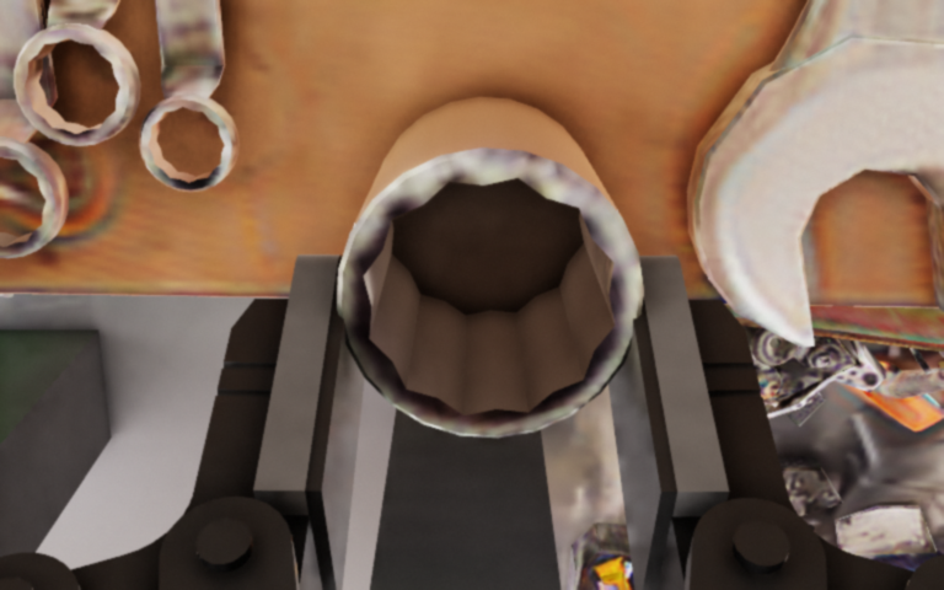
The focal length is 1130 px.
In this wrist-cam shot, is the ring wrench at (89, 28) right of the fingers?
=> no
5.3 centimeters forward along the gripper axis — would that still leave it short of the ring wrench at (89, 28)?
=> no
